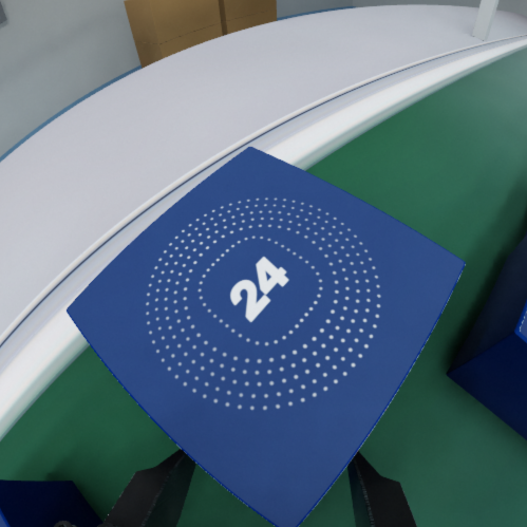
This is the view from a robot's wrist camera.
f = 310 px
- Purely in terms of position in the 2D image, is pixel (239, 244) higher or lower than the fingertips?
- Higher.
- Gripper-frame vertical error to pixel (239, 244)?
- 8.4 cm up.
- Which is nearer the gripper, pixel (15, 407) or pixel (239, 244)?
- Pixel (239, 244).
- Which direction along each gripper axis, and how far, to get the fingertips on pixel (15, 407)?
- 19.4 cm to the left, 2.2 cm down, 2.5 cm forward.
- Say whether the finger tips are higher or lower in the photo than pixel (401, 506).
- Higher.
